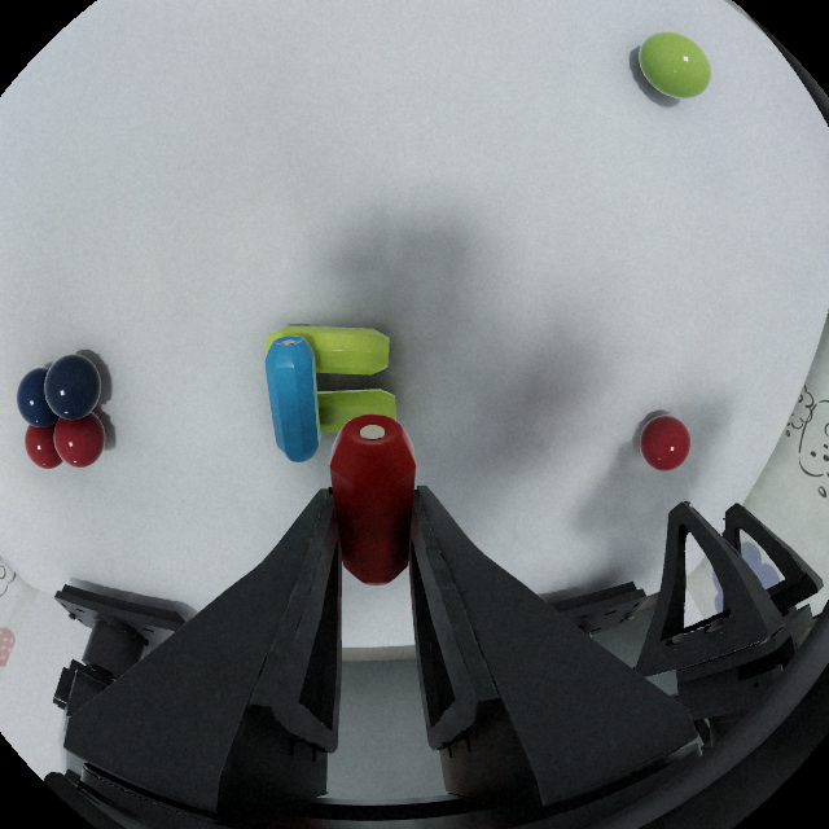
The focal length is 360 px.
I'd like to know the width of the blue rod at <294, 359>.
=> 1.9 centimeters
Determine the physical width of the red rod at <364, 517>.
=> 1.8 centimeters
Can you tell me whether the red rod at <364, 517> or the red ball at <90, 437> is closer to the camera?
=> the red rod
Let me know the depth of the blue rod at <294, 359>.
=> 12.4 centimeters
